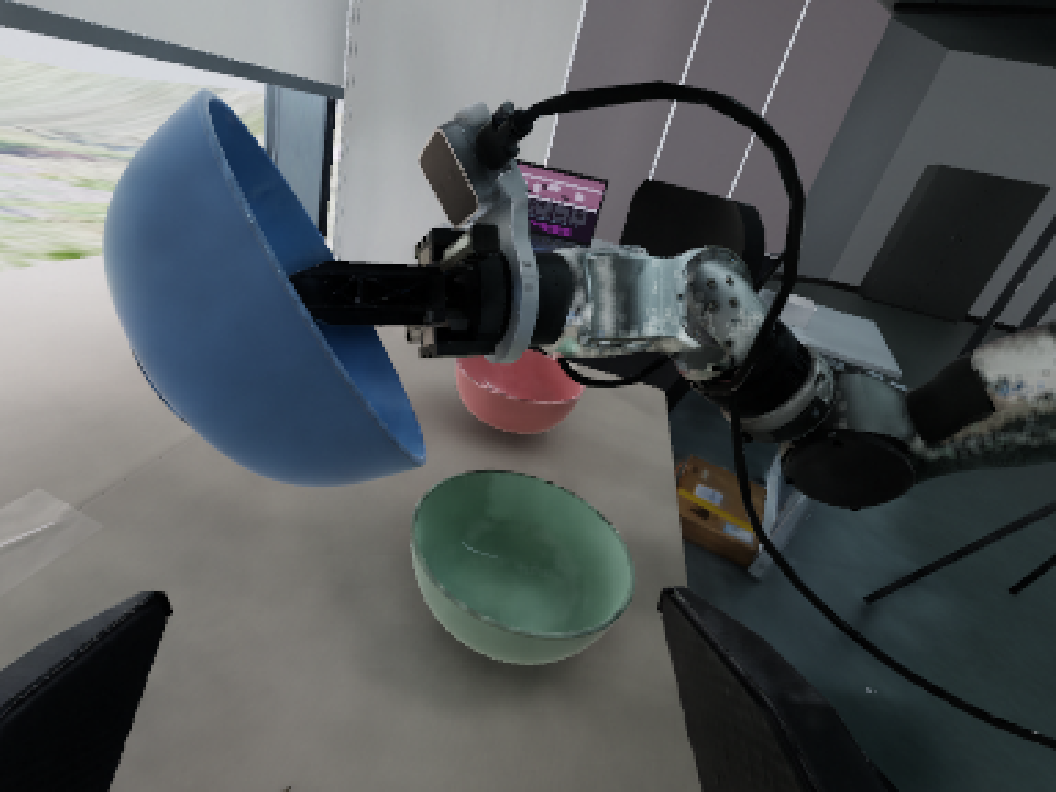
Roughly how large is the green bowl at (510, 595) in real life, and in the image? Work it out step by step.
Real size ≈ 13.1 cm
Edge pixels: (436, 484), (593, 641)
Size in pixels = √((593 - 436)² + (641 - 484)²) = 222 px
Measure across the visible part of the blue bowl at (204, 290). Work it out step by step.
Real size ≈ 10.0 cm
Edge pixels: (143, 143), (333, 486)
Size in pixels = √((333 - 143)² + (486 - 143)²) = 392 px
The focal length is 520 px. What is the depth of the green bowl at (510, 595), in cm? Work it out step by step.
Depth = focal length · real size / size in pixels = 520 · 13.1 / 222 = 30.7 cm
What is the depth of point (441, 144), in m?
0.242
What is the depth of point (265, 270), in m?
0.114
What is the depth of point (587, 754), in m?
0.261
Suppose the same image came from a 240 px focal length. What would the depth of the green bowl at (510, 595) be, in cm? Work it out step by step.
Depth = focal length · real size / size in pixels = 240 · 13.1 / 222 = 14.2 cm
